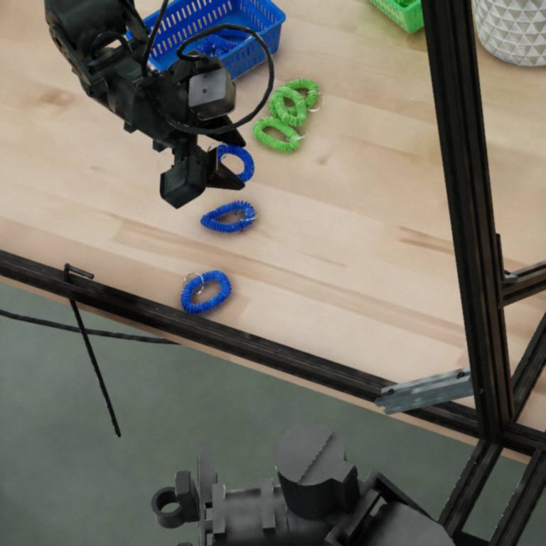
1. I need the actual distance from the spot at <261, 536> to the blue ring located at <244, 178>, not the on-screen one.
Approx. 0.55 m.
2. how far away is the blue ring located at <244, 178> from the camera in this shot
Approx. 2.09 m.
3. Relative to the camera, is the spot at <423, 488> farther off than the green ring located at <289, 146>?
Yes.
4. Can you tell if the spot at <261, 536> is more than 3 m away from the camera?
No.
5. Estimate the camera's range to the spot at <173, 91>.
Approx. 1.92 m.
